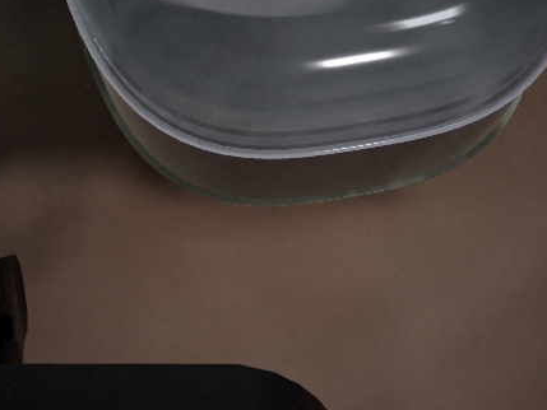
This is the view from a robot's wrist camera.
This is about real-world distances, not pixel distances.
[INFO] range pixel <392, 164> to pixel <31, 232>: 112 millimeters
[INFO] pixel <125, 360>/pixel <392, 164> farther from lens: pixel <125, 360>
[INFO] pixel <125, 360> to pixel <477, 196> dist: 109 millimeters
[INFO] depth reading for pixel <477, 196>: 187 millimeters
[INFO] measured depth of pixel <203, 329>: 180 millimeters
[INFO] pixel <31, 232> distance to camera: 185 millimeters
